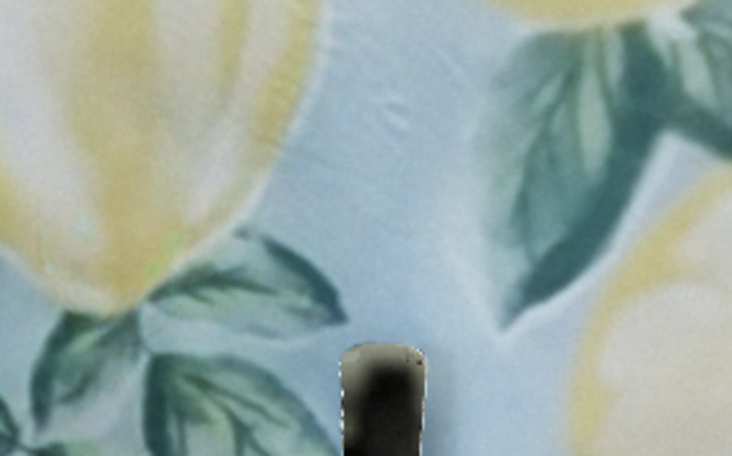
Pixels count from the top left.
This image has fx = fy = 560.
Tell me how far it is between the metal spoon near x=376, y=441 and the spot at pixel x=412, y=186.
A) 358 millimetres
B) 81 millimetres
C) 171 millimetres
D) 39 millimetres
D

Distance of the metal spoon near x=376, y=441 from the lens?
A) 123 millimetres
B) 186 millimetres
C) 81 millimetres
D) 53 millimetres
C

At what distance from the camera does the spot at pixel x=459, y=53 appear?
A) 86 millimetres
B) 60 millimetres
A

Tell me the distance from the camera to the spot at pixel x=261, y=24.
A) 189 millimetres
B) 39 millimetres
C) 18 millimetres
D) 86 millimetres
D

Let me know the depth of the spot at pixel x=600, y=441.
A) 10 millimetres
B) 85 millimetres
C) 41 millimetres
D) 20 millimetres
B

depth from camera for the spot at pixel x=618, y=214
A) 171 millimetres
B) 85 millimetres
B

If I'm looking through this camera, how far away is the spot at pixel x=160, y=110?
A) 373 millimetres
B) 86 millimetres
C) 179 millimetres
B

